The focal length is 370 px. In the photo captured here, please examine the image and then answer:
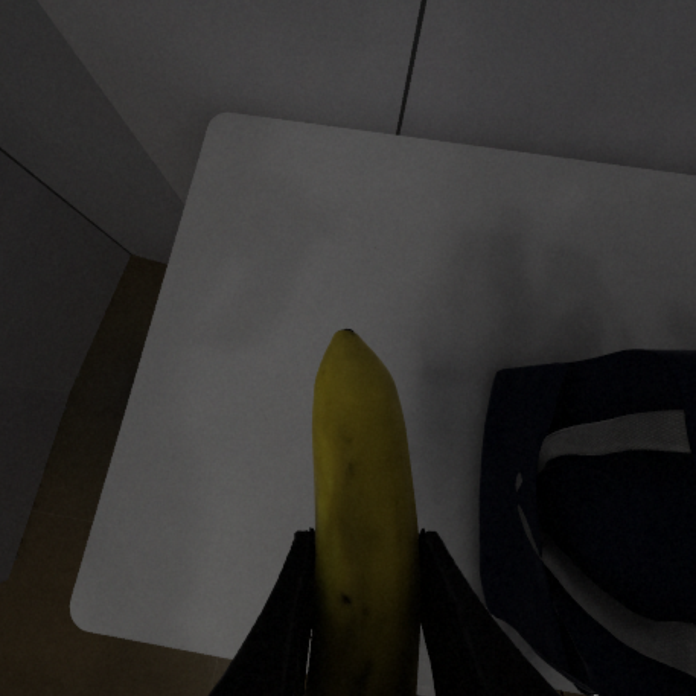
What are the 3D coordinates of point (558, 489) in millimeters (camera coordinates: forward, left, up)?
(280, -155, -105)

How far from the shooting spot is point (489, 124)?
0.439 m

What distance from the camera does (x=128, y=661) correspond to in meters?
1.009

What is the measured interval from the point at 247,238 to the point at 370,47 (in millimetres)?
237

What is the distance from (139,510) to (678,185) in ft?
2.385

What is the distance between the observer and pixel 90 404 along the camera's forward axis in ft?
3.746

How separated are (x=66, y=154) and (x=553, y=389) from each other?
90.8cm

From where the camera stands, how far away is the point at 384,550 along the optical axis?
0.103 meters

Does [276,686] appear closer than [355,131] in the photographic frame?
Yes

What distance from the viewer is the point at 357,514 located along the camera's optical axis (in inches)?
4.12

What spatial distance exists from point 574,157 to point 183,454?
59.1cm

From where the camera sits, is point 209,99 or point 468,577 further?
point 209,99

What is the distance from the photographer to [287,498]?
0.379 metres

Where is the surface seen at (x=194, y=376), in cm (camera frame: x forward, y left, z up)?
(40.2, 17.0, -3.1)

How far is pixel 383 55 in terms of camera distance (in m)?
0.375

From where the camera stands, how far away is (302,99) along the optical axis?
1.463 ft
